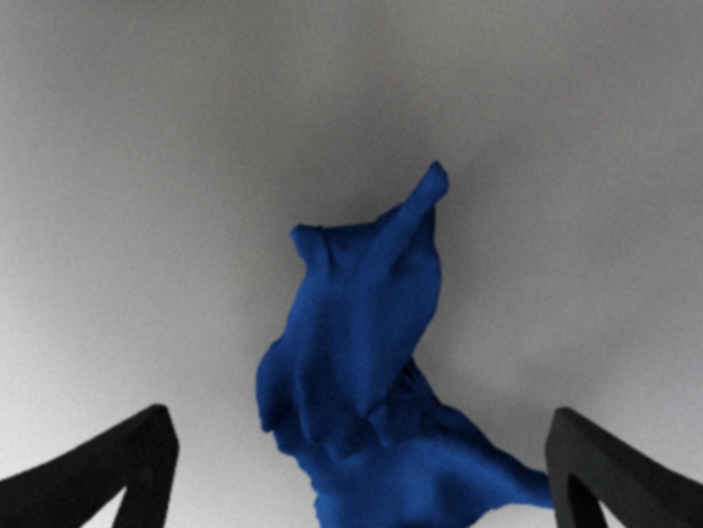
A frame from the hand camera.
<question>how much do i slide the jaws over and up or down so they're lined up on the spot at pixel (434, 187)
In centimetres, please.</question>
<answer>1.4 cm to the right / 5.3 cm up.</answer>
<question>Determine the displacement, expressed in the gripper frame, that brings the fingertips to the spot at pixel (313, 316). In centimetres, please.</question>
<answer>0.9 cm to the left / 2.5 cm up / 1.0 cm forward.</answer>
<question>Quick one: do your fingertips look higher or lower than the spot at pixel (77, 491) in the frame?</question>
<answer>Higher.</answer>
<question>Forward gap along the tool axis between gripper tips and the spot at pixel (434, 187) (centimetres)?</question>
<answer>0.8 cm.</answer>
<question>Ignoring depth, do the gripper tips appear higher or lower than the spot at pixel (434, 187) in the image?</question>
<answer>Lower.</answer>
